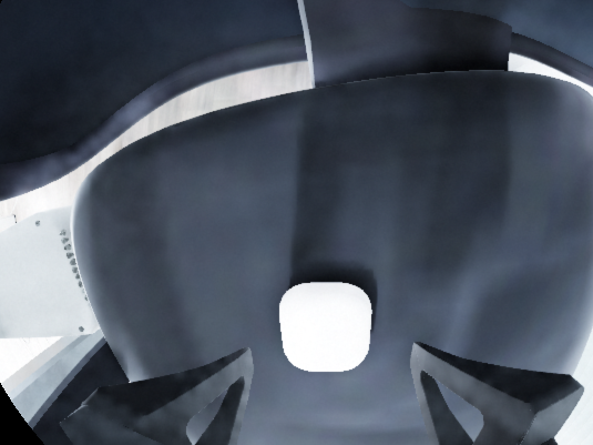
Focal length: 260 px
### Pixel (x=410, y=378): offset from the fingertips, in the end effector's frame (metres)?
Move the gripper 0.060 m right, 0.067 m down and 0.050 m forward.

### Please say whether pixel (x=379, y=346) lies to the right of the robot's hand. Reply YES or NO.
YES

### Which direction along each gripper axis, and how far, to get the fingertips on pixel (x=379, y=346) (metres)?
The TCP reaches pixel (x=379, y=346) after a tool-frame translation of 0.033 m right, 0.029 m down and 0.048 m forward.

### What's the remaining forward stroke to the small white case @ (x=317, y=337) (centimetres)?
2.6 cm.

